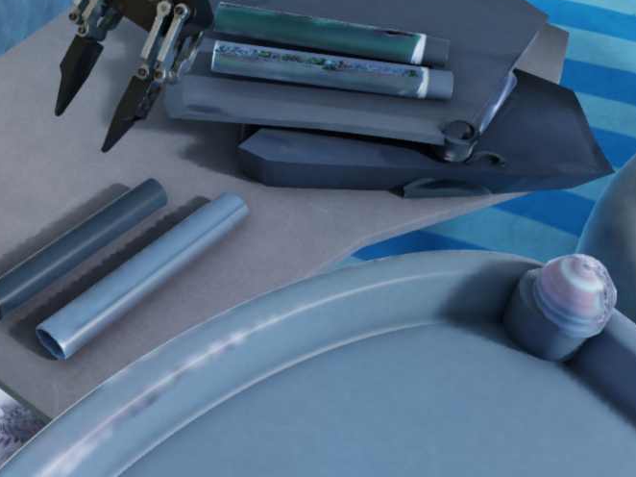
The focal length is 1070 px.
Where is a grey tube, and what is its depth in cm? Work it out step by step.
Pixel: (146, 275)
Endpoints: (45, 347), (241, 200)
Apparent span = √((241 − 45)² + (347 − 200)²) = 245 px
True span ≈ 20.1 cm
Depth = focal length × true span ÷ apparent span = 1070 × 20.1 ÷ 245 = 87.8 cm
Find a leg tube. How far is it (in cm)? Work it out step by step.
Pixel: (343, 77)
Endpoints: (213, 55), (452, 86)
Apparent span = √((452 − 213)² + (86 − 55)²) = 241 px
True span ≈ 20.1 cm
Depth = focal length × true span ÷ apparent span = 1070 × 20.1 ÷ 241 = 89.2 cm
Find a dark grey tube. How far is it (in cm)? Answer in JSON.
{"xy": [57, 257], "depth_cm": 81.5}
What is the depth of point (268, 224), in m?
0.88
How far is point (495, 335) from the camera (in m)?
0.44
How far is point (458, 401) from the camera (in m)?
0.42
